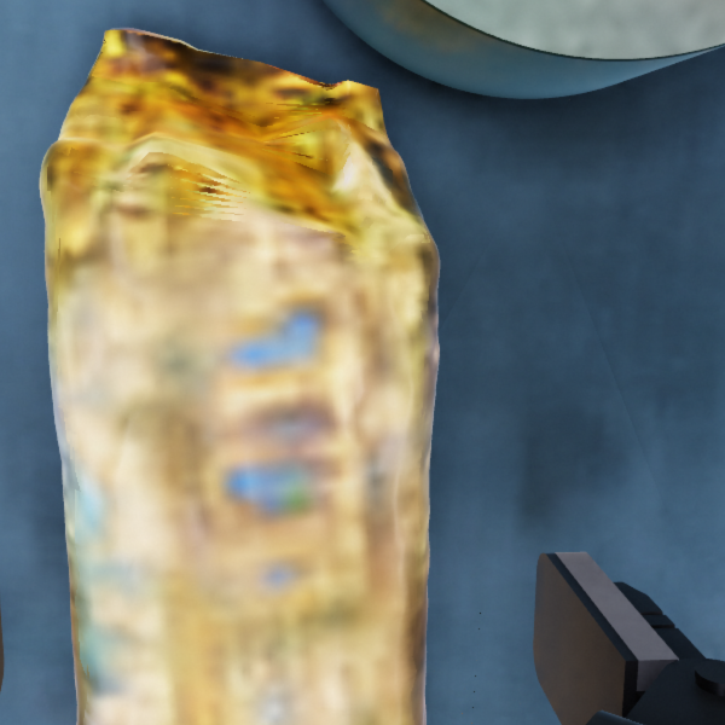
Out of the spot at pixel (653, 720) and the spot at pixel (604, 585), which one is the farther away?
Answer:
The spot at pixel (604, 585)
From this vantage point, how far off is the golden snack package seen at (307, 671)?
Answer:
128 mm
What is the true 3D distance from the spot at pixel (436, 57) to the spot at pixel (653, 720)?
Answer:
98 mm
Tell me the distance between the camera and the spot at pixel (599, 132).
Answer:
166 mm
Measure how far the golden snack package seen at (307, 671) and the spot at pixel (604, 585) are from each other.
Answer:
44 mm
Please tell me the depth of the spot at pixel (3, 12) as seen from the camera.
Answer:
153 mm
What is the distance between the spot at pixel (599, 132) and the spot at pixel (3, 12), measured point to point?
Answer:
107 mm
How far does the spot at pixel (92, 16) sit from the spot at pixel (260, 100)?
Answer:
36 mm
